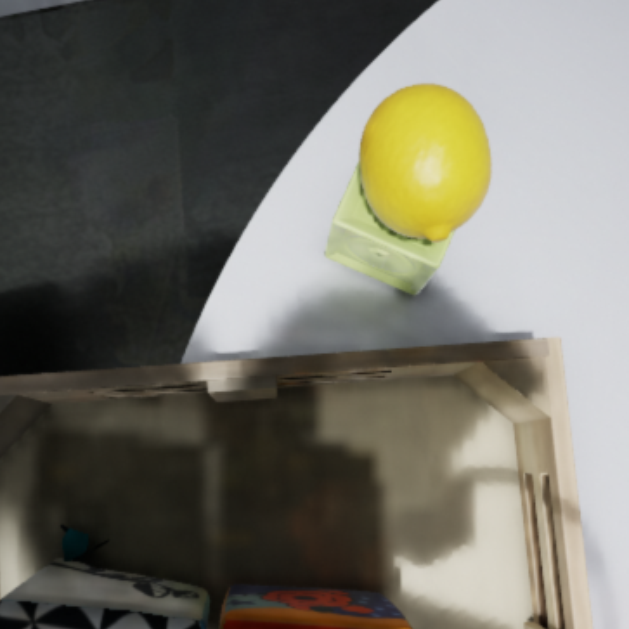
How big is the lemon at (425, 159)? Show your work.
Real size ≈ 5.9 cm
Edge pixels: (425, 83), (425, 239)
Size in the image = 239 - 83 = 156 px
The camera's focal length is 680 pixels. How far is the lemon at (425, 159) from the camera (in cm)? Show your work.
Depth = focal length × real size / size in the image = 680 × 5.9 / 156 = 25.7 cm
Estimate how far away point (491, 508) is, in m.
0.347
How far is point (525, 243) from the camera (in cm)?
36.5
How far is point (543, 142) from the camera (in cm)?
37.0
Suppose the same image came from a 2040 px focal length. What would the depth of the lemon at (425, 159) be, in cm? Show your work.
Depth = focal length × real size / size in the image = 2040 × 5.9 / 156 = 77.2 cm
